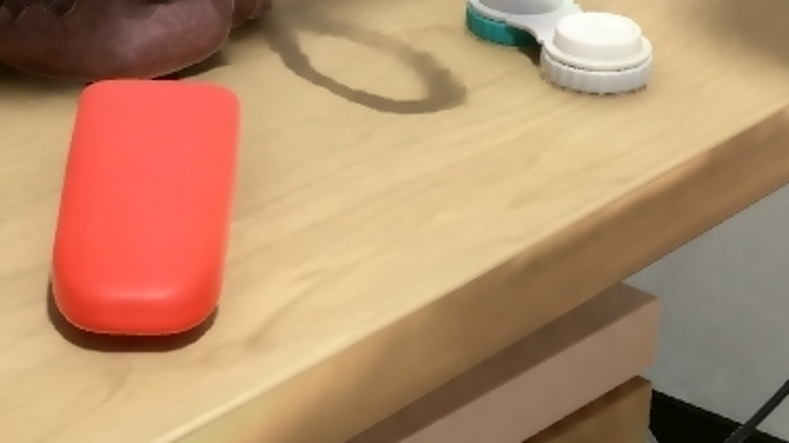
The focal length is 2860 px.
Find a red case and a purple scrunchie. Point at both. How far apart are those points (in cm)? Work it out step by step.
Red case: at (171, 237), depth: about 65.7 cm
Purple scrunchie: at (93, 28), depth: about 77.0 cm
Difference across the image: about 7.3 cm
Depth difference = 77.0 - 65.7 = 11.3 cm
Distance = sqrt(difference across the image^2 + depth difference^2) = sqrt(7.3^2 + 11.3^2) = 13.5 cm
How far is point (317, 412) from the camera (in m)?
0.66
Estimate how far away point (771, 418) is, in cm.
198.8
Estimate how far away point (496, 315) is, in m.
0.71
